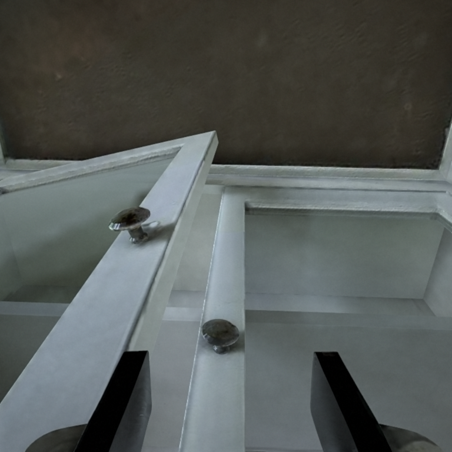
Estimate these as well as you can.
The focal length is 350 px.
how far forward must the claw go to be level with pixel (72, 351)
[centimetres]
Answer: About 6.6 centimetres along the axis.
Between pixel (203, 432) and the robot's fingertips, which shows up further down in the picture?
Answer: Pixel (203, 432) is further down in the picture.
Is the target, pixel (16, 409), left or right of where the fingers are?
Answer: Left, judging by the image.
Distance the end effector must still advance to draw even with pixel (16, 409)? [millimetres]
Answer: About 36 millimetres along the axis.
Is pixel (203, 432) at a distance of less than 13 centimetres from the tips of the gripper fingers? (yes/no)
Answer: no
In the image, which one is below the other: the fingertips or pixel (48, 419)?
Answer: In the image, pixel (48, 419) is below the fingertips.
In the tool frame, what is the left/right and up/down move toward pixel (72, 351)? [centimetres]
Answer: It's 8.1 centimetres to the left and 3.6 centimetres down.
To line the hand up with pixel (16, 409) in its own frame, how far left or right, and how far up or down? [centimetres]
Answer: To line the gripper up with pixel (16, 409) in its own frame, it should move 9.3 centimetres to the left and 4.5 centimetres down.
